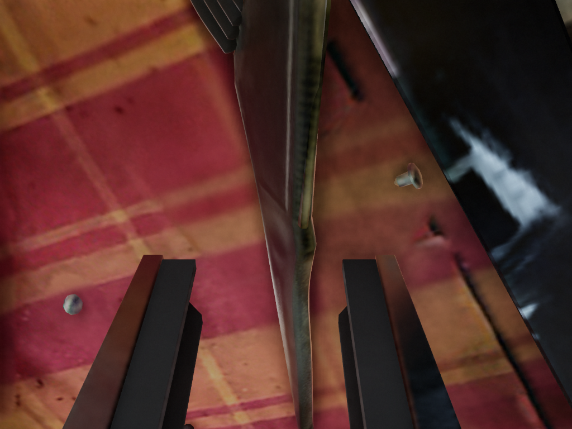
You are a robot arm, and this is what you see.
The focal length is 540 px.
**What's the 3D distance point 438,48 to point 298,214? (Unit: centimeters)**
4.5 centimeters

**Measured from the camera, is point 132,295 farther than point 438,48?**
yes

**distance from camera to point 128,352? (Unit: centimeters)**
9.9 centimeters

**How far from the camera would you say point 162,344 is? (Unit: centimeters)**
10.2 centimeters

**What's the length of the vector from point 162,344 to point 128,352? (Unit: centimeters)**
0.6 centimeters

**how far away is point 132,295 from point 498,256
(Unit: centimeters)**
7.2 centimeters

